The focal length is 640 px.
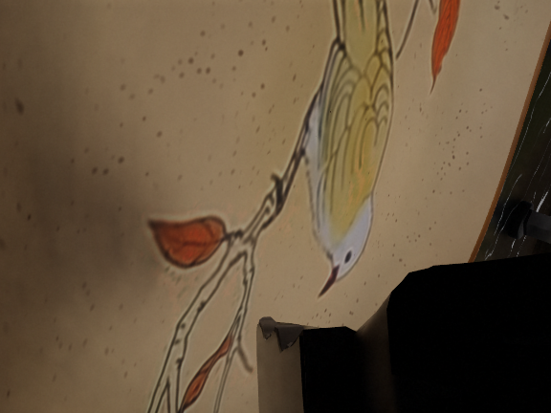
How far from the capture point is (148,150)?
0.095 meters

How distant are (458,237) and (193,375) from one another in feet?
0.380

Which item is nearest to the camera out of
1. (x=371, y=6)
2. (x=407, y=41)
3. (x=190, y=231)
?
(x=190, y=231)

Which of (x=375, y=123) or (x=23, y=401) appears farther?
(x=375, y=123)

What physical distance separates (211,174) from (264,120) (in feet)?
0.052

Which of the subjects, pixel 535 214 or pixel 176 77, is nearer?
pixel 176 77

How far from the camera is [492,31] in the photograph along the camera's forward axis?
189 mm

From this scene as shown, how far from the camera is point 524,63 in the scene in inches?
7.93

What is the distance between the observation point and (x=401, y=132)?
0.173m

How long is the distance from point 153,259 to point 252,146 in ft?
0.092

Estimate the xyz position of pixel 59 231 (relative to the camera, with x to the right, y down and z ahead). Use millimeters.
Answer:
(-28, 3, 83)

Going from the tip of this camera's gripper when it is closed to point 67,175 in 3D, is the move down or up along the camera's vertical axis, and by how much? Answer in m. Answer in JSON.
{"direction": "up", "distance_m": 0.019}

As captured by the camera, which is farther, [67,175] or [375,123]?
[375,123]

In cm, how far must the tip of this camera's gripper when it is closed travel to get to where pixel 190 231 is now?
2.2

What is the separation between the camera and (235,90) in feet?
0.351

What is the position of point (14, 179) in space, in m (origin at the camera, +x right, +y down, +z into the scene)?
(-0.029, -0.003, 0.070)

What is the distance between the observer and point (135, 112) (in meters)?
0.090

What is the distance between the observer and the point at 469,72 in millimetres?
194

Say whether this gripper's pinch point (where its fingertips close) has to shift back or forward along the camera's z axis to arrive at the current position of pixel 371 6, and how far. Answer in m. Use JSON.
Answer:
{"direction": "forward", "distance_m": 0.044}

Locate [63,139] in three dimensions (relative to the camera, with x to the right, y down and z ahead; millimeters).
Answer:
(-26, -8, 79)

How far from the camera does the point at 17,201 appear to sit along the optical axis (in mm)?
72

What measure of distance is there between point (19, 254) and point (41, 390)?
0.066 feet

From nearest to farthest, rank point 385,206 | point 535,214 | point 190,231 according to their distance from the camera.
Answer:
point 190,231 < point 385,206 < point 535,214

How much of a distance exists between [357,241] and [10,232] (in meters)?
0.116

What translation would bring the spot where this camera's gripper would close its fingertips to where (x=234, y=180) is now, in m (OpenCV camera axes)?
(0.012, -0.020, 0.024)

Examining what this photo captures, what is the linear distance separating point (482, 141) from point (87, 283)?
15.4cm

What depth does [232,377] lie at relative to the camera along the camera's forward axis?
14.3 cm
